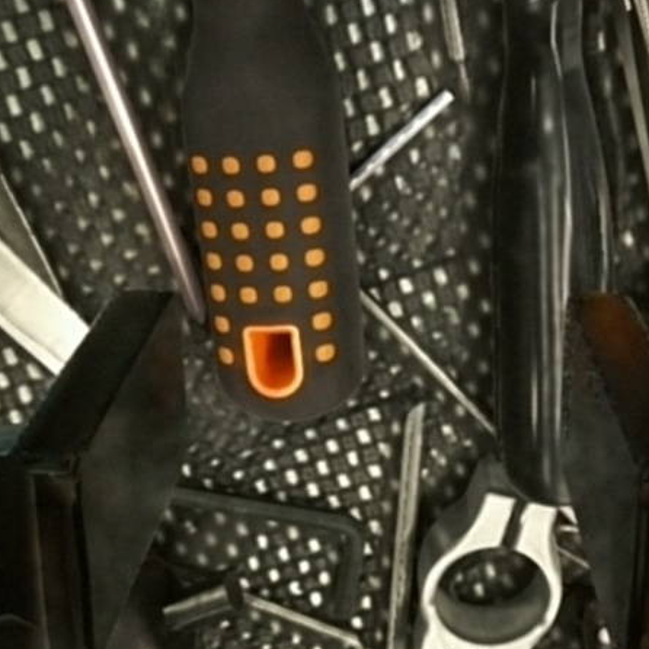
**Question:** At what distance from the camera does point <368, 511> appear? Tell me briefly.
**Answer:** Seen from the camera, point <368, 511> lies at a depth of 263 mm.

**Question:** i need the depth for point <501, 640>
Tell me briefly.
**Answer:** From the viewpoint of this photo, point <501, 640> is 260 mm away.

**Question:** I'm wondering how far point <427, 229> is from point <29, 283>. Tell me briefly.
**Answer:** The 3D distance between point <29, 283> and point <427, 229> comes to 81 mm.

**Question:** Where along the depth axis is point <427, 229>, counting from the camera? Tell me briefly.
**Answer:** The camera sees point <427, 229> at a depth of 233 mm.

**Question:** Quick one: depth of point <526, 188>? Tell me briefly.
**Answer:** The distance from the camera to point <526, 188> is 206 mm.

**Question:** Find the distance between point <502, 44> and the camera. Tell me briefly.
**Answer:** In camera coordinates, point <502, 44> has a depth of 215 mm.

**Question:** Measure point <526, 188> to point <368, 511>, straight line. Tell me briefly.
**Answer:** distance from point <526, 188> to point <368, 511> is roughly 92 mm

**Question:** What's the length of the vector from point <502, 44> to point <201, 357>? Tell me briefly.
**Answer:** The direct distance between point <502, 44> and point <201, 357> works out to 93 mm.

